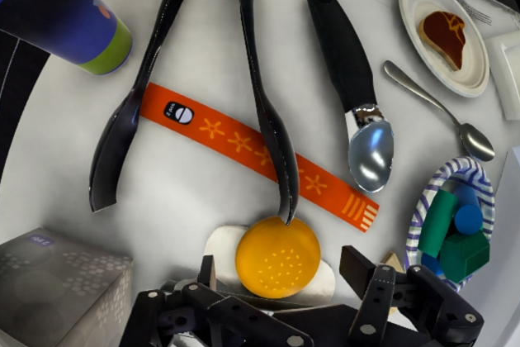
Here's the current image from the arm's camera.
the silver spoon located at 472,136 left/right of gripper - right
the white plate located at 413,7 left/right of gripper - right
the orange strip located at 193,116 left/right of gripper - left
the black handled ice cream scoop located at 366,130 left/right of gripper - right
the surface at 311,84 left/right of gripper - right
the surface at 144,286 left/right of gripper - left
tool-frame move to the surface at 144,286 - left by 11.3 cm / down by 4.8 cm / forward by 3.4 cm
